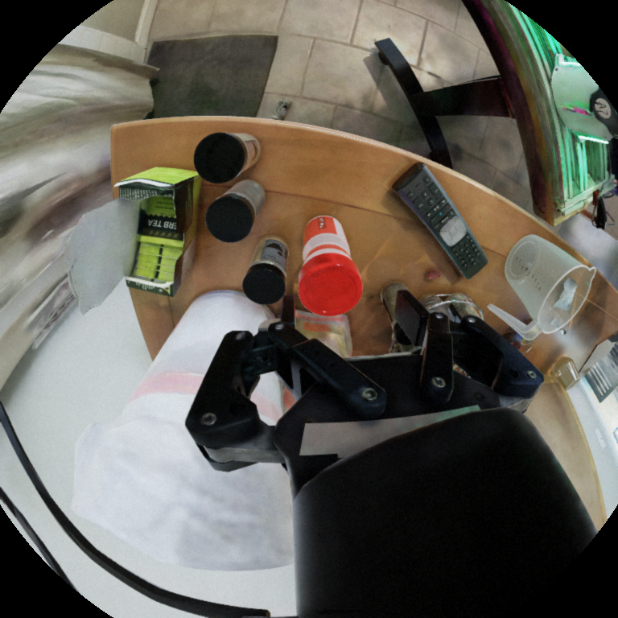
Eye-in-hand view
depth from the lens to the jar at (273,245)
Depth: 11.2 inches.
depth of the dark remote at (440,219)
Depth: 10.6 inches.
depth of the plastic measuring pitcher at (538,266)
Depth: 9.8 inches.
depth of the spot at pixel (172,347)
Depth: 10.2 inches.
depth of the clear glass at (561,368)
Depth: 20.2 inches.
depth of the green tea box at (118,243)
Depth: 8.3 inches.
